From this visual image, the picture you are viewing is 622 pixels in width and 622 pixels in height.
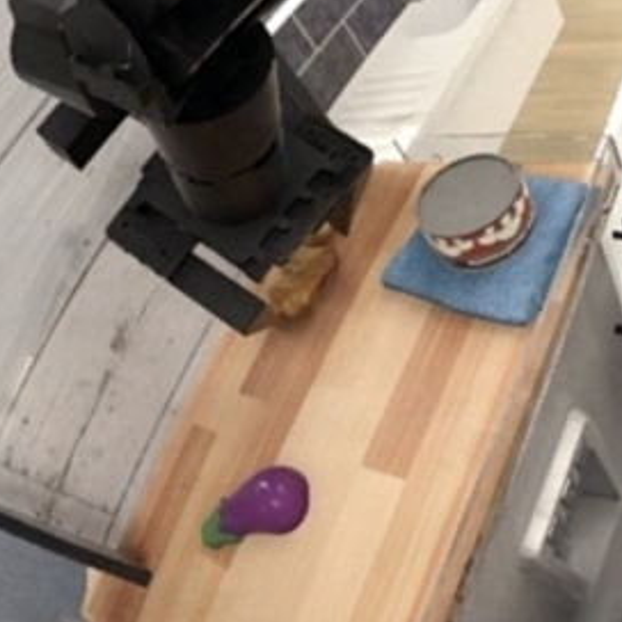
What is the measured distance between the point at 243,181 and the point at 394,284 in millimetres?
139

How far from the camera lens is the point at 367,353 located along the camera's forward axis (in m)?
0.371

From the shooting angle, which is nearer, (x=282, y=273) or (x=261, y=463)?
(x=261, y=463)

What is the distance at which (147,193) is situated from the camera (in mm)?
325

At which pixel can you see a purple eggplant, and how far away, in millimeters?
(266, 497), 331 millimeters

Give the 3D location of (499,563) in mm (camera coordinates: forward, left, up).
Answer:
(339, -110, -152)

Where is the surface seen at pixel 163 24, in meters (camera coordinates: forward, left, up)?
(0.162, 0.045, 0.080)

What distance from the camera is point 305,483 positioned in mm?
341

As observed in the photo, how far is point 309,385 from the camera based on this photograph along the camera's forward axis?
38.4 cm

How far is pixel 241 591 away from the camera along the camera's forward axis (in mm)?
332

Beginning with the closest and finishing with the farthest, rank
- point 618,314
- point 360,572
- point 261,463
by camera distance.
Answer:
point 360,572 → point 261,463 → point 618,314

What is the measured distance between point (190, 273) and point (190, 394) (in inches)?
5.50

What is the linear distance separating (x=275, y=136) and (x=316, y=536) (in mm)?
205

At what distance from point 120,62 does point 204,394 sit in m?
0.298

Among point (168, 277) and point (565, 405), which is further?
point (565, 405)

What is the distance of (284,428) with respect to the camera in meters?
0.377

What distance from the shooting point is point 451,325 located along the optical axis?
13.58 inches

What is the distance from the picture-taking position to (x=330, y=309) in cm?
41.0
